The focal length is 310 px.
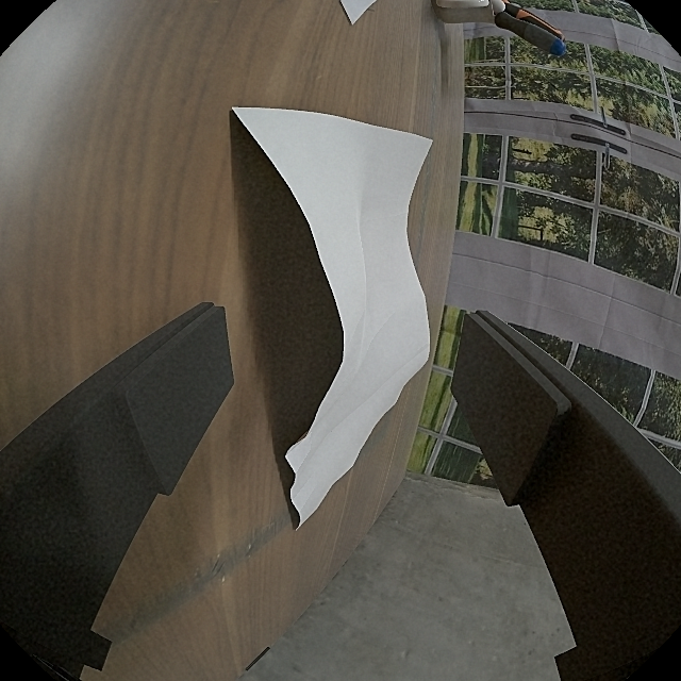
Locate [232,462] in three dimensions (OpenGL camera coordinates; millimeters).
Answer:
(-51, -58, -130)

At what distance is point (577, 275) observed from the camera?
44.0cm

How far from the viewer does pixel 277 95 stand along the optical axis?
3.94 inches

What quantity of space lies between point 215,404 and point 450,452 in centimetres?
61.0

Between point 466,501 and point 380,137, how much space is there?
0.663m

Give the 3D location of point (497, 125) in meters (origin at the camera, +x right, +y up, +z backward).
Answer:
(0.330, 0.453, -0.471)

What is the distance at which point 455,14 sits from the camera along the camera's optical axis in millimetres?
236

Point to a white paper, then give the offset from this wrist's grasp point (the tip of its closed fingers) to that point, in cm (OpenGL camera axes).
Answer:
(328, 169), offset (-0.6, 7.4, -3.8)

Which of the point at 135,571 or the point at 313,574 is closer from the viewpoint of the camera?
the point at 135,571

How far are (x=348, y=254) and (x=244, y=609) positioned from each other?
0.816 ft

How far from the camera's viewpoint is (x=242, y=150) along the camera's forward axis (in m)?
0.096

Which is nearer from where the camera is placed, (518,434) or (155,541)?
(518,434)

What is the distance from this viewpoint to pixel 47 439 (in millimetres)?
22

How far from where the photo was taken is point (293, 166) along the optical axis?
3.73 inches

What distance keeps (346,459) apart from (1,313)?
0.249 m

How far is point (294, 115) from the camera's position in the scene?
103 millimetres

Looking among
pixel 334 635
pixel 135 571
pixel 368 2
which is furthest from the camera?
pixel 334 635

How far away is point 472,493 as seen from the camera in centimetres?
58.8
